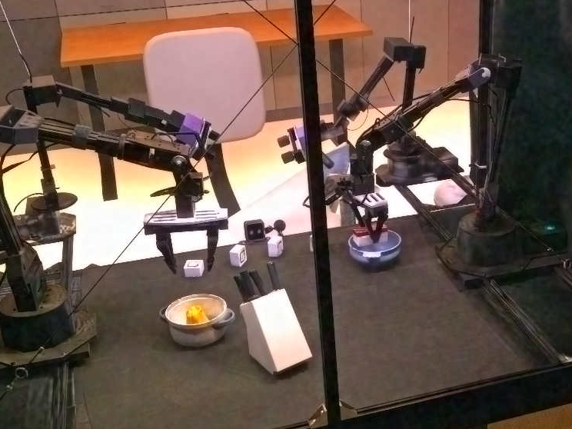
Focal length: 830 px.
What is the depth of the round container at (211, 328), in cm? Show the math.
True span ~ 12.0 cm
Edge pixels: (171, 334), (225, 303)
Span in pixels = sqrt((225 - 171)**2 + (334 - 303)**2) = 62 px
Distance = focal length * true span / span in pixels = 830 * 12.0 / 62 = 160.6 cm
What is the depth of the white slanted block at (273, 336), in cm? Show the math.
True span ~ 14.1 cm
Edge pixels: (257, 298), (287, 370)
Span in pixels = sqrt((287 - 257)**2 + (370 - 298)**2) = 78 px
Distance = focal length * true span / span in pixels = 830 * 14.1 / 78 = 150.0 cm
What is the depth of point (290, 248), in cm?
197.2
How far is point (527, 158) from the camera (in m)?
1.934
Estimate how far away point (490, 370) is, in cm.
151.3
